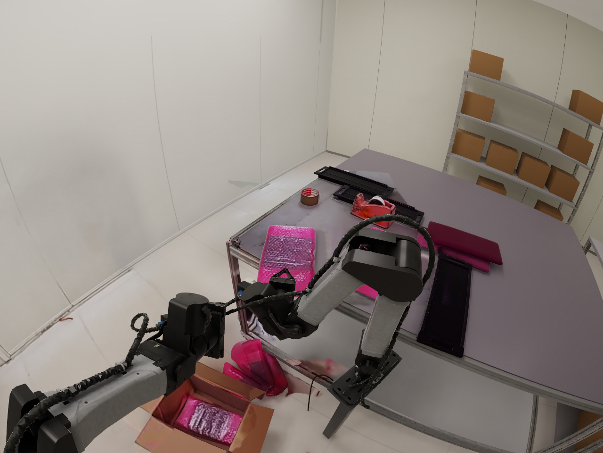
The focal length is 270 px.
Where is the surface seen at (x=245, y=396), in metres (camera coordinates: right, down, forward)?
(-0.248, 0.748, 1.024)

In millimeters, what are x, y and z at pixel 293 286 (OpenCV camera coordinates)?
(-19, 146, 652)

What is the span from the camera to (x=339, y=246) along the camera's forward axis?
43.1cm

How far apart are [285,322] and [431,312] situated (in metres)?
0.515

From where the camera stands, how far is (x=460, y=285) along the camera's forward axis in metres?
0.869

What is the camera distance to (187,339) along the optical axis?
0.373 metres

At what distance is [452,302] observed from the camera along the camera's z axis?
0.805 m

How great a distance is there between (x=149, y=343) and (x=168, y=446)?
2.930 ft

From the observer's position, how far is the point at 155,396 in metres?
0.283

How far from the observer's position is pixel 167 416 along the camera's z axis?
98.2 cm

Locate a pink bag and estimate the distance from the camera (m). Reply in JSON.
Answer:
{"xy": [254, 358], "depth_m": 1.288}

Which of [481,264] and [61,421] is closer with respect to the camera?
[61,421]

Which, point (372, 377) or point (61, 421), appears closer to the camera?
point (61, 421)

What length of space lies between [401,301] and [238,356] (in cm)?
122.1

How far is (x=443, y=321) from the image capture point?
0.744 metres

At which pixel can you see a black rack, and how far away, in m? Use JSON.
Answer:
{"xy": [436, 324], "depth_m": 0.734}

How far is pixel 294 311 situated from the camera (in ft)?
1.713

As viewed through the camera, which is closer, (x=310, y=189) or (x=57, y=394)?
(x=57, y=394)

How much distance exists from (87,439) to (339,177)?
5.101 feet
